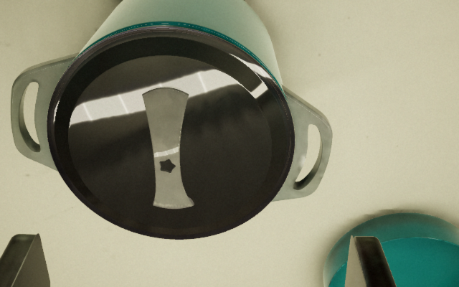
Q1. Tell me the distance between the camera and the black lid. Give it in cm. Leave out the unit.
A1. 22.8

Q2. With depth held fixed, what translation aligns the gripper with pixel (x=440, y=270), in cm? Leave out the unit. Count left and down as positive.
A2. -16.6, 17.9

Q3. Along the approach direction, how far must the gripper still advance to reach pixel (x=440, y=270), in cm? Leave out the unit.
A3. 16.9

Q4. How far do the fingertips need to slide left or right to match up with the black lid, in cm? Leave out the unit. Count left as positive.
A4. 1.0

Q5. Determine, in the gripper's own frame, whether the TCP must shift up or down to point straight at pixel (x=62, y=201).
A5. down

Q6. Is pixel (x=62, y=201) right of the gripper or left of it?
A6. left

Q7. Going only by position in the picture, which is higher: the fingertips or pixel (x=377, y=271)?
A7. the fingertips

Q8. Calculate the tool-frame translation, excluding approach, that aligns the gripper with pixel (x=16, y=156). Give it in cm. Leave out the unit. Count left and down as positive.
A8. 13.1, 8.4

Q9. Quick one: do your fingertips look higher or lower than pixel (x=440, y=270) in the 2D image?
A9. higher

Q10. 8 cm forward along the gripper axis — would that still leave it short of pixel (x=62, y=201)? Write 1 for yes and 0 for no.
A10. 1

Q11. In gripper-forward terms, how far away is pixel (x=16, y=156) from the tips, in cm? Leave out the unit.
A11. 17.6

